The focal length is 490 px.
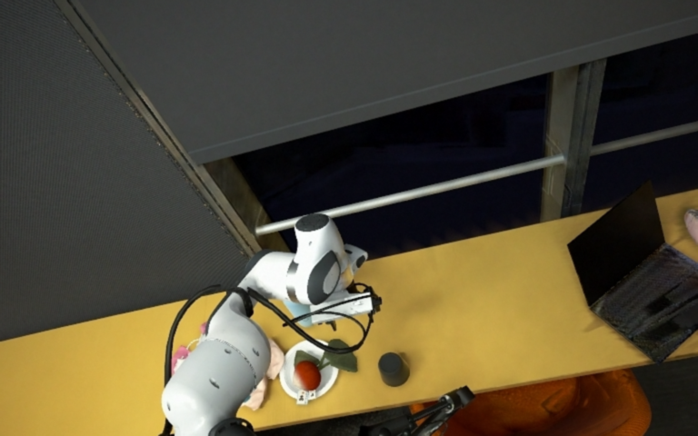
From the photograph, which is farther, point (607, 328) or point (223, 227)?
point (223, 227)

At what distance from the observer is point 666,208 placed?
4.630ft

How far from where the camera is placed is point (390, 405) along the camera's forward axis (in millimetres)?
1279

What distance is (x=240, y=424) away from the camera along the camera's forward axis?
673 millimetres

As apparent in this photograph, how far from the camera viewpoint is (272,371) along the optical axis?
4.576ft

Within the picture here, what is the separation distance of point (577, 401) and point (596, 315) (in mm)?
361

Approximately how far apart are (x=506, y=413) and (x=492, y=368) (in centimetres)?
30.6

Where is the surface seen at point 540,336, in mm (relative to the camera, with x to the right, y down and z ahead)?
(499, 310, 1285)

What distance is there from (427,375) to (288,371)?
394 millimetres

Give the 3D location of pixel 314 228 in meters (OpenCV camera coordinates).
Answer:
(-0.068, 0.020, 0.957)

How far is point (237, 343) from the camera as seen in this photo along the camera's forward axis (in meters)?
0.740

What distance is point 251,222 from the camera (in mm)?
1510

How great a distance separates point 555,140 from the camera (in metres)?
1.438

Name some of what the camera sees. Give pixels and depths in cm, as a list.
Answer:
- laptop (643, 308): 124.9 cm
- dark grey cup (396, 373): 125.9 cm

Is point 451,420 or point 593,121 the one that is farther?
point 451,420

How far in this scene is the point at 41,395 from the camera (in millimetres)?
1575

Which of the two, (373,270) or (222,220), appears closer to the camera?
(222,220)

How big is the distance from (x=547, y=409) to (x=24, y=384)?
1.664 m
